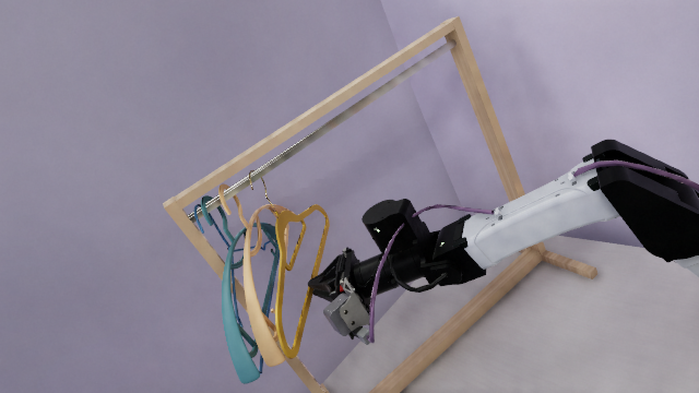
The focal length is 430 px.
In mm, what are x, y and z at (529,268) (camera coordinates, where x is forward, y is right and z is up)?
(1002, 422, -168)

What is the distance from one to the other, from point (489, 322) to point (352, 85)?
0.599 metres

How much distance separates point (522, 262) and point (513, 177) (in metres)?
0.220

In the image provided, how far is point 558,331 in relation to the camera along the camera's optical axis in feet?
2.771

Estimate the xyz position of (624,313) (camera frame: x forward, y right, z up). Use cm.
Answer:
(80.9, 52.2, -22.3)

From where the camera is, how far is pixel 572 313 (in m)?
0.862

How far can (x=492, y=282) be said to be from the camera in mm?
1001

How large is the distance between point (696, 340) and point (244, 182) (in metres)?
0.792

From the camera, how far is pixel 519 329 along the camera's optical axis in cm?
89.2

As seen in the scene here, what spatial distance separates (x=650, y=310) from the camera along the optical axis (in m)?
0.790

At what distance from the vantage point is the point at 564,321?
0.857m

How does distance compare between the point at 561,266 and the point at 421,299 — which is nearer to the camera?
the point at 561,266

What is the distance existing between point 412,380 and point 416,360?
4.1cm

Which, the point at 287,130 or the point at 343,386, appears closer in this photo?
the point at 287,130

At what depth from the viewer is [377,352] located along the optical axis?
3.376 feet

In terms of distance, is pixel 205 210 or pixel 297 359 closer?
pixel 205 210

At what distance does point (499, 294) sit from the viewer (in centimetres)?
97.5
